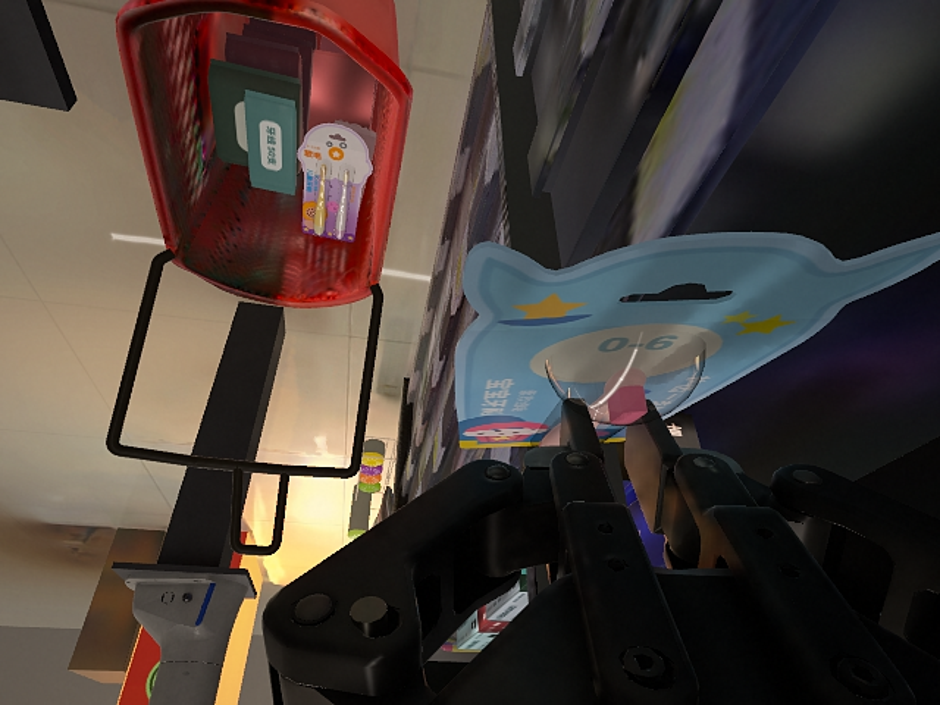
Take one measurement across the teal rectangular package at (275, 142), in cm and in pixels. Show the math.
True size ≈ 7.5 cm
Endpoints: (246, 142), (296, 142)
Apparent size = 296 - 246 = 50 px
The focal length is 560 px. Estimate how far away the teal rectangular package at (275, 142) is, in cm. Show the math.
Depth = focal length * true size / apparent size = 560 * 7.5 / 50 = 84.0 cm
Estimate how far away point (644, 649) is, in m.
0.070
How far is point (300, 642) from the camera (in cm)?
7.8
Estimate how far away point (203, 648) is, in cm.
102.8
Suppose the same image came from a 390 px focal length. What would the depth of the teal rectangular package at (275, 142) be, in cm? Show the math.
Depth = focal length * true size / apparent size = 390 * 7.5 / 50 = 58.5 cm
